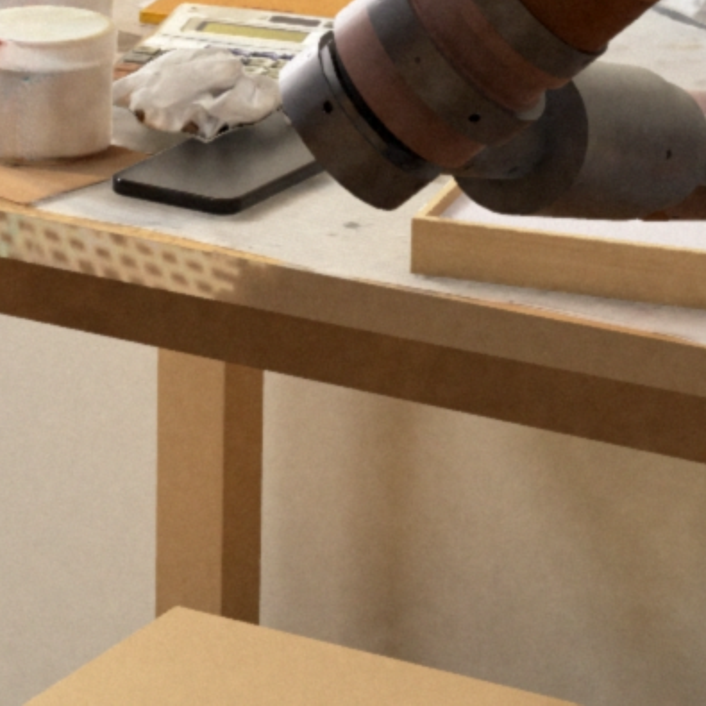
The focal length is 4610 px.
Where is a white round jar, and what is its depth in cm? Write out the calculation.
Position in the image: (38, 126)
Edges: (42, 73), (42, 164)
Size in the image = 164 − 73 = 91 px
True size ≈ 4.8 cm
Distance from the camera = focal length × true size / size in the image = 4610 × 4.8 / 91 = 243.2 cm
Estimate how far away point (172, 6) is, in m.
2.639
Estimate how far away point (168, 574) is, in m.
3.512
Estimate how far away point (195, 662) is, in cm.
341.4
